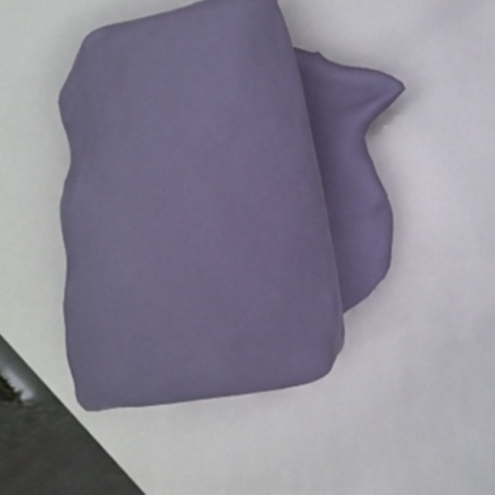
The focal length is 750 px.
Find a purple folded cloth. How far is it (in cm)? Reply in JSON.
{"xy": [187, 106], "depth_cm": 18.1}
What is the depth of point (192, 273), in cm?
18.3
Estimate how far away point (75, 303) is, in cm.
19.3
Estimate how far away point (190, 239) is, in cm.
18.3
